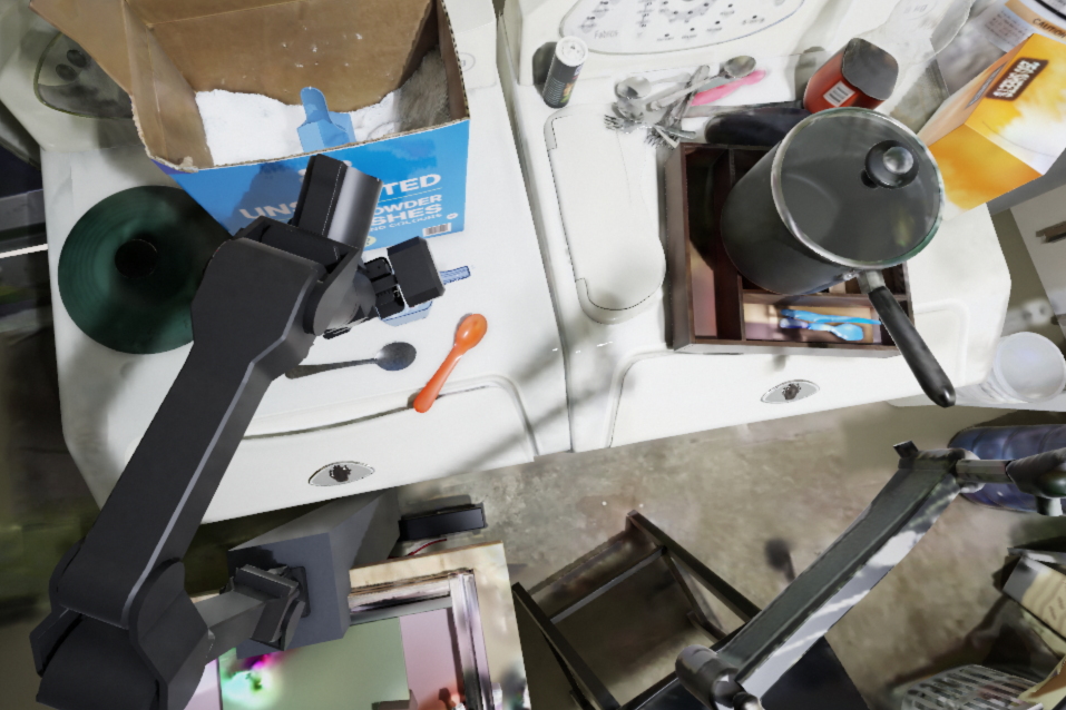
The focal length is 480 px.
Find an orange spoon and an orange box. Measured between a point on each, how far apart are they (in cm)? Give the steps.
Orange spoon: at (473, 333), depth ≈ 67.0 cm
Orange box: at (983, 150), depth ≈ 61.7 cm
Gap across the image ≈ 69.5 cm
Depth gap = 67.0 − 61.7 = 5.3 cm
Distance = √(gap across the image² + depth gap²) = √(69.5² + 5.3²) = 69.7 cm
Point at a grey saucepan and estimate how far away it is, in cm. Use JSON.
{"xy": [744, 243], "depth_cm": 59.7}
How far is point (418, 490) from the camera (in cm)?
150.8
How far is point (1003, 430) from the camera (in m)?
1.474
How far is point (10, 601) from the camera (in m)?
1.413
